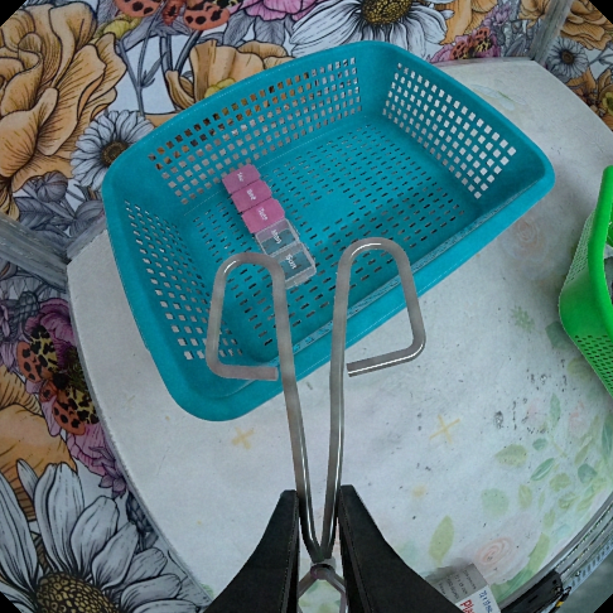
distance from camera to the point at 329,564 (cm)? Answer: 6.8 cm
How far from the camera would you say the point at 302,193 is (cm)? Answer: 29.1 cm
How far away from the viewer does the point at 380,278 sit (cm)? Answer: 25.9 cm
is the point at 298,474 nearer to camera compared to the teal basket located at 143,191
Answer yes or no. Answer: yes
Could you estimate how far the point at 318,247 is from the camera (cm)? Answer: 27.3 cm
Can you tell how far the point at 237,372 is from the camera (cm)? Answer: 9.4 cm
